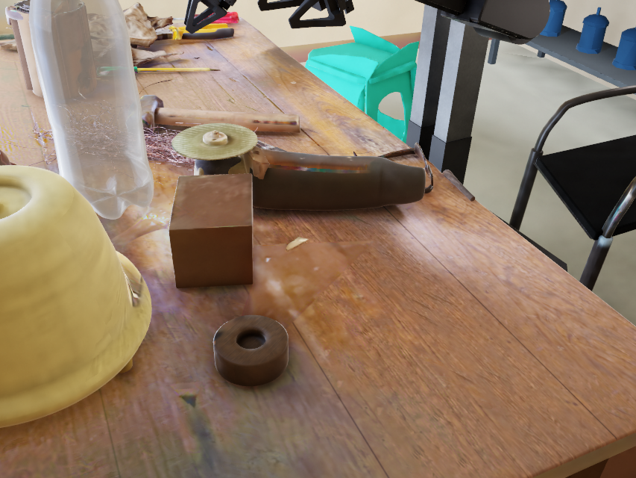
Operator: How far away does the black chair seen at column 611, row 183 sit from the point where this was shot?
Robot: Looking through the camera, the black chair seen at column 611, row 183 is about 1.67 meters away.
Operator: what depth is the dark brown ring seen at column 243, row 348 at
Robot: The estimated depth of the dark brown ring seen at column 243, row 348 from the camera is 0.58 meters.
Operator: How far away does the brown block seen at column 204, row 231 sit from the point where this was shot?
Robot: The brown block seen at column 204, row 231 has a depth from the camera of 0.66 meters.
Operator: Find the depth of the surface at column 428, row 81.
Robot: The surface at column 428, row 81 has a depth from the camera of 1.49 meters.
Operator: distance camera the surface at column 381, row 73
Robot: The z-distance from the camera to the surface at column 381, row 73 is 2.21 meters.
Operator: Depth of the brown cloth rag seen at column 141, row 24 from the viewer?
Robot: From the viewpoint of this photo, the brown cloth rag seen at column 141, row 24 is 1.34 meters away.
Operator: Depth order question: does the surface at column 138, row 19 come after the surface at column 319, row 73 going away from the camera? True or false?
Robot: false
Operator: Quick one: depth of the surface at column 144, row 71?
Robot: The range from the camera to the surface at column 144, row 71 is 1.22 meters.
